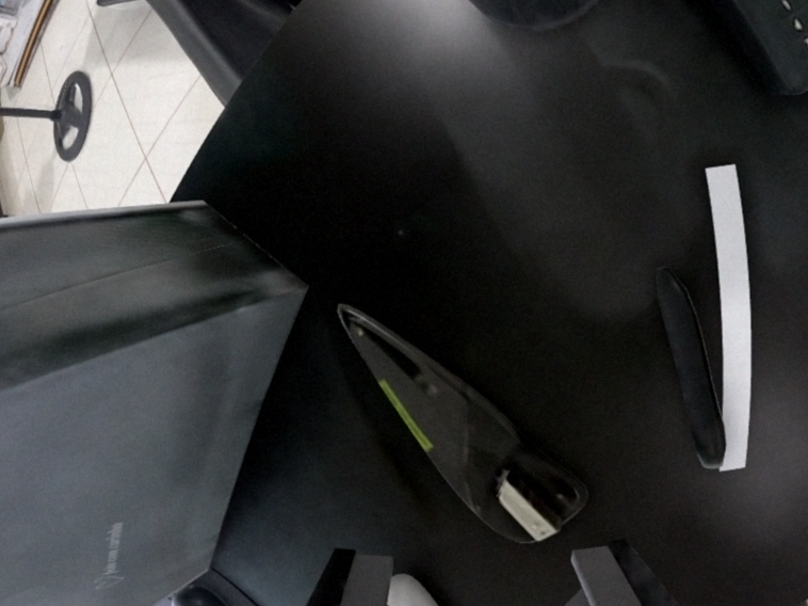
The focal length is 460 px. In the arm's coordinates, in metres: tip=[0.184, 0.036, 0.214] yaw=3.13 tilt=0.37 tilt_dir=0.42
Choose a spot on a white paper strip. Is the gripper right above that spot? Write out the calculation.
White paper strip: pixel (739, 370)
Going straight down, the gripper lands at: (556, 369)
Error right in the picture ≈ 0.084 m
Error up in the picture ≈ 0.006 m
Picture right, in the arm's axes = (cos(yaw), sin(yaw)) = (cos(3.13), sin(3.13)) = (-1.000, 0.012)
Picture up, in the arm's axes = (-sin(yaw), cos(yaw)) = (-0.012, -1.000)
Move = error right · picture right + error up · picture up = 0.084 · (-1.000, 0.012) + 0.006 · (-0.012, -1.000) = (-0.084, -0.005) m
Target = tip + move = (0.184, 0.036) + (-0.084, -0.005) = (0.100, 0.031) m
Length of the move = √((-0.084)² + (-0.005)²) = 0.084 m
Lined up (within 0.02 m)? 0.084 ≥ 0.02, so no
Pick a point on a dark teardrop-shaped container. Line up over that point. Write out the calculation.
Dark teardrop-shaped container: pixel (468, 427)
Going straight down, the gripper lands at: (556, 369)
Error right in the picture ≈ -0.039 m
Error up in the picture ≈ -0.030 m
Picture right, in the arm's axes = (cos(yaw), sin(yaw)) = (cos(3.13), sin(3.13)) = (-1.000, 0.012)
Picture up, in the arm's axes = (-sin(yaw), cos(yaw)) = (-0.012, -1.000)
Move = error right · picture right + error up · picture up = -0.039 · (-1.000, 0.012) + (-0.030) · (-0.012, -1.000) = (0.039, 0.030) m
Target = tip + move = (0.184, 0.036) + (0.039, 0.030) = (0.223, 0.066) m
Length of the move = √(0.039² + 0.030²) = 0.049 m
Lined up before the move (within 0.02 m)? 0.049 ≥ 0.02, so no
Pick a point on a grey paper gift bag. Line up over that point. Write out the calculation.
Grey paper gift bag: pixel (41, 452)
Going straight down, the gripper lands at: (556, 369)
Error right in the picture ≈ -0.151 m
Error up in the picture ≈ -0.004 m
Picture right, in the arm's axes = (cos(yaw), sin(yaw)) = (cos(3.13), sin(3.13)) = (-1.000, 0.012)
Picture up, in the arm's axes = (-sin(yaw), cos(yaw)) = (-0.012, -1.000)
Move = error right · picture right + error up · picture up = -0.151 · (-1.000, 0.012) + (-0.004) · (-0.012, -1.000) = (0.151, 0.002) m
Target = tip + move = (0.184, 0.036) + (0.151, 0.002) = (0.335, 0.038) m
Length of the move = √(0.151² + 0.002²) = 0.151 m
Lined up before the move (within 0.02 m)? 0.151 ≥ 0.02, so no
